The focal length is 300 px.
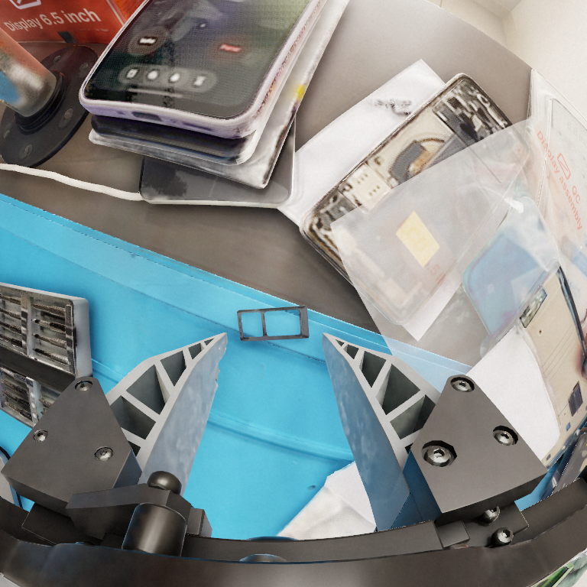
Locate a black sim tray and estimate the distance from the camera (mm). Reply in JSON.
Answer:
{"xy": [303, 319], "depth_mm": 130}

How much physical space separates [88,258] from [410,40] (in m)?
0.223

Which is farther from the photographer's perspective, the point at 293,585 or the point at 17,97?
the point at 17,97

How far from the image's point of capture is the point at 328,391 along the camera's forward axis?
135mm

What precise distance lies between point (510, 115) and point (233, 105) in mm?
175

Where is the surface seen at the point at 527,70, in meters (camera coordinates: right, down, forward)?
(0.178, -0.169, 0.130)

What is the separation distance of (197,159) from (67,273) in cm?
9.2

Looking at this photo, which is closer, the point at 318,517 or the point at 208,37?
the point at 208,37

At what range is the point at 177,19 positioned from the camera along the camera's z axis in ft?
0.269

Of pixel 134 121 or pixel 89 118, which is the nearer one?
pixel 134 121

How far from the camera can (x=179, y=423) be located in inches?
2.48

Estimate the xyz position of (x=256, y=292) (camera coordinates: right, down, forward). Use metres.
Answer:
(-0.016, -0.001, 0.130)

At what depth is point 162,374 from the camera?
7.1cm

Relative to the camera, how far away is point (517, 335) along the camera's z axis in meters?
0.126

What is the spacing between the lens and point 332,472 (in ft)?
0.454

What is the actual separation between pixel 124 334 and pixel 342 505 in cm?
14.6

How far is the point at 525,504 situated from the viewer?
0.496 feet

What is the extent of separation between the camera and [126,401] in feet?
0.199

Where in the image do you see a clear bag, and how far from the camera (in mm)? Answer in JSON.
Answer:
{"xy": [442, 255], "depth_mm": 122}
